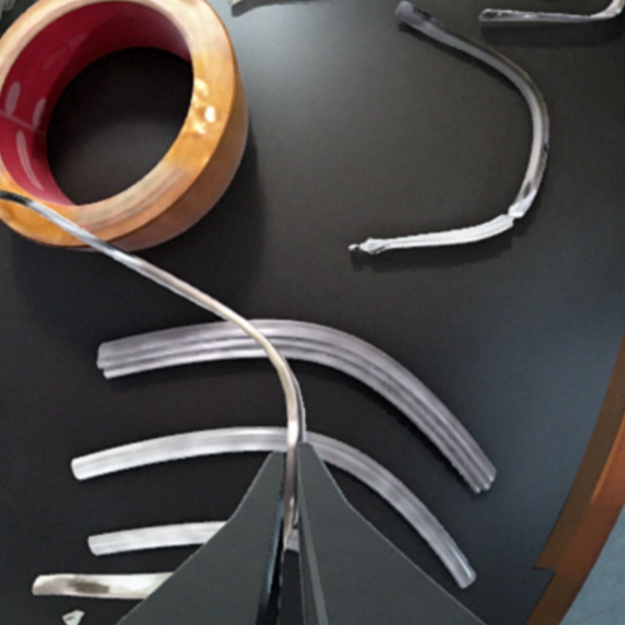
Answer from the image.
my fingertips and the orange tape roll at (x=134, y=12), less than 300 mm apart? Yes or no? yes
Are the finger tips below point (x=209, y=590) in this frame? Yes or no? no
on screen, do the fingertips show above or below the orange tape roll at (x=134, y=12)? below
